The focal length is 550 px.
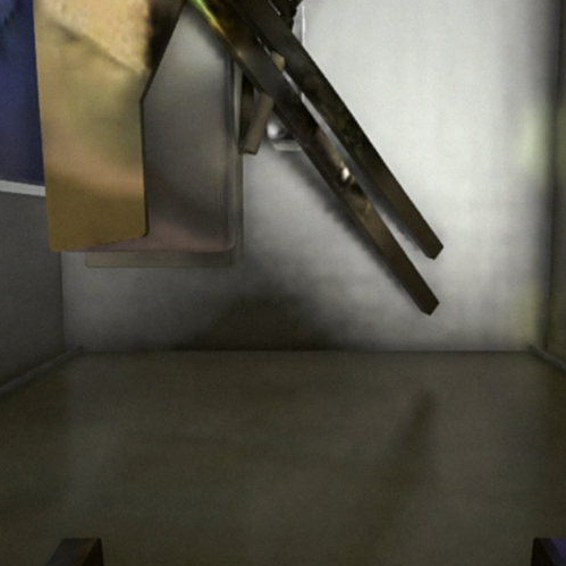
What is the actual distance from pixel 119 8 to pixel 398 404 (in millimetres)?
219

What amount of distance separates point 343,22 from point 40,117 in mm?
200

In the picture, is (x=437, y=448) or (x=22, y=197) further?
(x=22, y=197)

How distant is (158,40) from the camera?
24.7cm

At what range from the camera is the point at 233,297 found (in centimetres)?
37.1

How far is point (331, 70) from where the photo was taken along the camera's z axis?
353 mm

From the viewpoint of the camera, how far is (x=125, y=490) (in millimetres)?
180

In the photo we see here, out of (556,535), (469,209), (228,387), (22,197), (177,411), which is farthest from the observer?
(469,209)

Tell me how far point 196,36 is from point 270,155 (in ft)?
0.380

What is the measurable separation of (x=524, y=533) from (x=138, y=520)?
0.355ft

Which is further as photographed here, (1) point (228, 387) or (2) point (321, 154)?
(1) point (228, 387)

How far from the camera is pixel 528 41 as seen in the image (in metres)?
0.346

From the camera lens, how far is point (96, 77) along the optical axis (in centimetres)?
24.7

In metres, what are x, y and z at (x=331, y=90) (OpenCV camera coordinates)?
(0.024, -0.093, 0.262)

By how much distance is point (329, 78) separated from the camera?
1.162 feet

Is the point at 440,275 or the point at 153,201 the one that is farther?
the point at 440,275

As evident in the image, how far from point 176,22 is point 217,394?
0.178 meters

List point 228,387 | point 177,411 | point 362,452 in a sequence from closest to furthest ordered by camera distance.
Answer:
point 362,452, point 177,411, point 228,387

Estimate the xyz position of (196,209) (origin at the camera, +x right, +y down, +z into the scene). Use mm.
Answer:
(-41, -35, 261)

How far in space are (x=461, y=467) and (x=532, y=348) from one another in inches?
7.79

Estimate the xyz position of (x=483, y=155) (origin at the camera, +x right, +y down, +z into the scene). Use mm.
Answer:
(132, -84, 355)

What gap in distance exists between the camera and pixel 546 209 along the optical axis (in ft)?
1.170

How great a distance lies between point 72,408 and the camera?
26.0cm
